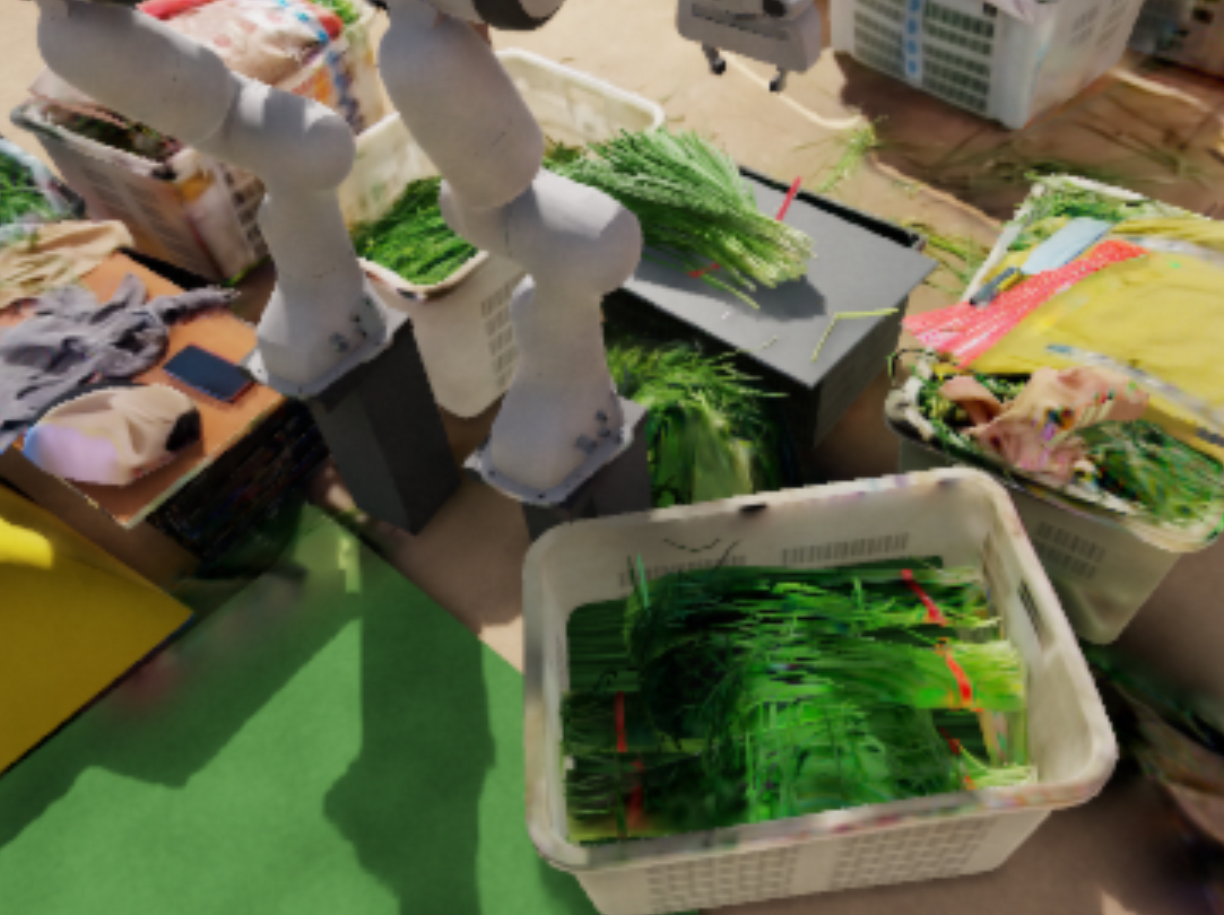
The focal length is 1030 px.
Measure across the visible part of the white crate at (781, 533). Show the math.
Physical size: about 67.1 cm
Opposite edges: (526, 729), (1081, 653)
Size in pixels = sqrt((1081 - 526)^2 + (729 - 653)^2) = 560 px
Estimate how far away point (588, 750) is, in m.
1.361
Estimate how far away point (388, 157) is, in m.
2.093
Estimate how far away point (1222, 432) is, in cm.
140.0
